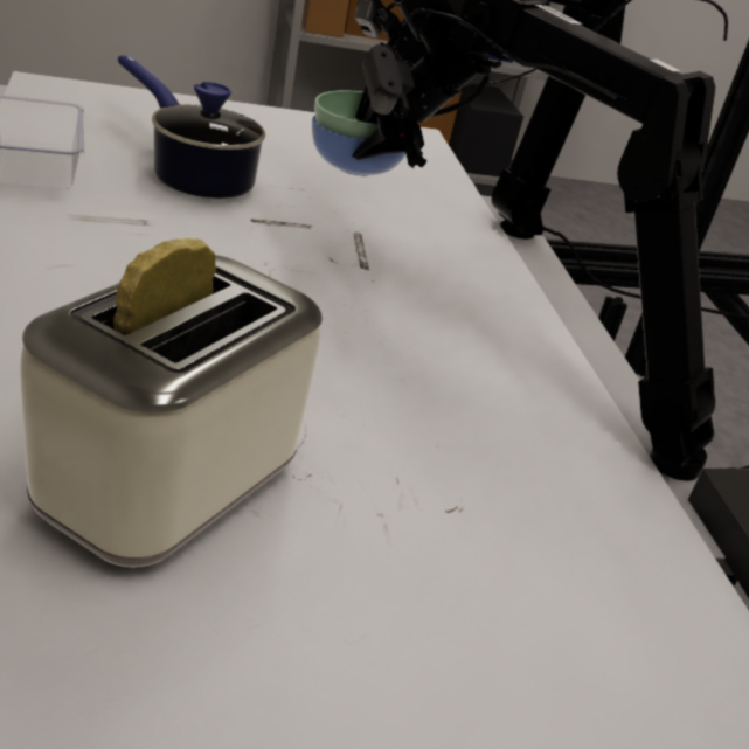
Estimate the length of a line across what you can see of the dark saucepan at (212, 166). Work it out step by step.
Physical span ≈ 15.5 cm
Opposite edges: (153, 157), (256, 173)
Apparent span = √((256 − 153)² + (173 − 157)²) = 104 px
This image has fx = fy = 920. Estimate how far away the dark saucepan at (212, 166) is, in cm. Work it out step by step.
Depth = focal length × physical span ÷ apparent span = 920 × 15.5 ÷ 104 = 137.1 cm
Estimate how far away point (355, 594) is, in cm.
79.8
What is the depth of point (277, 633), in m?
0.746
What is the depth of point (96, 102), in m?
1.619
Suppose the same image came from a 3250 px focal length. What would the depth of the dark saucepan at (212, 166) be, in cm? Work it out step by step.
Depth = focal length × physical span ÷ apparent span = 3250 × 15.5 ÷ 104 = 484.4 cm
